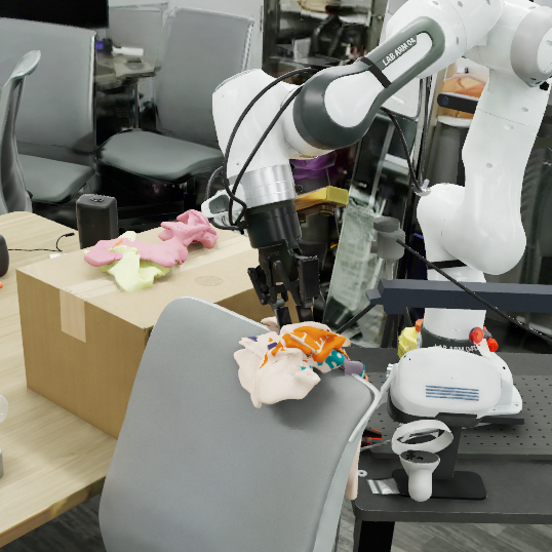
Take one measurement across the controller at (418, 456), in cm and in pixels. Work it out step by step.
Actual span ≈ 8.1 cm
Opposite edges: (391, 446), (437, 464)
Span in the image = sqrt((437 - 391)^2 + (464 - 446)^2) = 49 px
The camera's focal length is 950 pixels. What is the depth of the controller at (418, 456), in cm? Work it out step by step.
Depth = focal length * actual span / span in the image = 950 * 8.1 / 49 = 157.0 cm
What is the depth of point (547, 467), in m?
1.711
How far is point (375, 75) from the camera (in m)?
1.243
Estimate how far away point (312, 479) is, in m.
1.318
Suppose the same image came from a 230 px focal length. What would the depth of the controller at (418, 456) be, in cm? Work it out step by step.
Depth = focal length * actual span / span in the image = 230 * 8.1 / 49 = 38.0 cm
